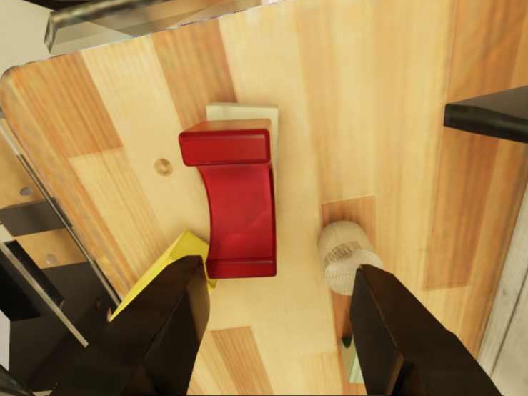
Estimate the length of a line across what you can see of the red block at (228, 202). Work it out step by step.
Real size ~ 6.2 cm
Opposite edges: (224, 120), (232, 278)
Size in pixels = sqrt((232 - 224)**2 + (278 - 120)**2) = 158 px
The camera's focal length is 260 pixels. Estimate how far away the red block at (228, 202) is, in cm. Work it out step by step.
Depth = focal length * real size / size in pixels = 260 * 6.2 / 158 = 10.2 cm
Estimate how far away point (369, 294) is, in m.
0.07
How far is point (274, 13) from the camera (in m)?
0.10
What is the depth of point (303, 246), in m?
0.15
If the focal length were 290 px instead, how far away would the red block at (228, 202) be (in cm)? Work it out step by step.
Depth = focal length * real size / size in pixels = 290 * 6.2 / 158 = 11.4 cm
